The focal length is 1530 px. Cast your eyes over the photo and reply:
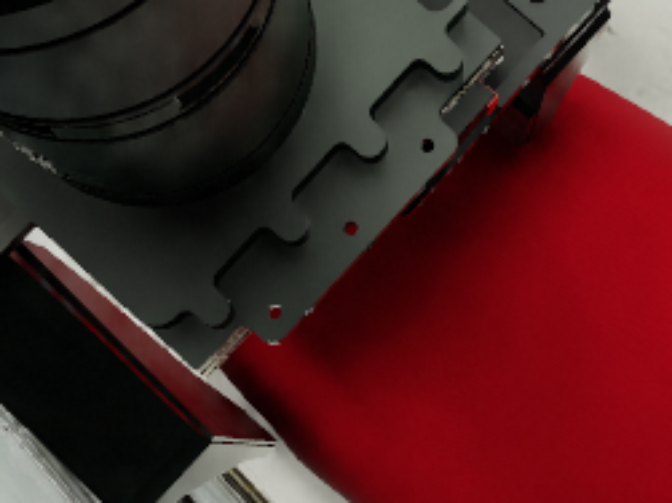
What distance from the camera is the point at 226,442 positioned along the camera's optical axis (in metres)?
0.303

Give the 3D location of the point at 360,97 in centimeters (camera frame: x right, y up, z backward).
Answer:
(0.4, 2.7, -26.7)

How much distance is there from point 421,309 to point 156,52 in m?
0.150

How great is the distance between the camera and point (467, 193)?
0.333 m

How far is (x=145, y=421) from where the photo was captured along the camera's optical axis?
0.286m

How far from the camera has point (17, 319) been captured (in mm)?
291

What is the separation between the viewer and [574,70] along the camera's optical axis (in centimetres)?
30.6

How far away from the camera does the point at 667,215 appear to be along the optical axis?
30.3cm

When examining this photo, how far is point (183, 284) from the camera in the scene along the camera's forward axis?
265 mm

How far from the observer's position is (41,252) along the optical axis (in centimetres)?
31.2

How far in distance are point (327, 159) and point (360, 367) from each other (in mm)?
78

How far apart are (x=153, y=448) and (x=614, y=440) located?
8.7 centimetres

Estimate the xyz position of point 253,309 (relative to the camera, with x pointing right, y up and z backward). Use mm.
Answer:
(-14, -10, -268)

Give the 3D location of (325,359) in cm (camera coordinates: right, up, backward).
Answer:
(-0.2, -2.4, -34.0)

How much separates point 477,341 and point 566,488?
0.040 meters

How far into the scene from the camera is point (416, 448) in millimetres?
320

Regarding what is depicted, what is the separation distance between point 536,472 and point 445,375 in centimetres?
3.3
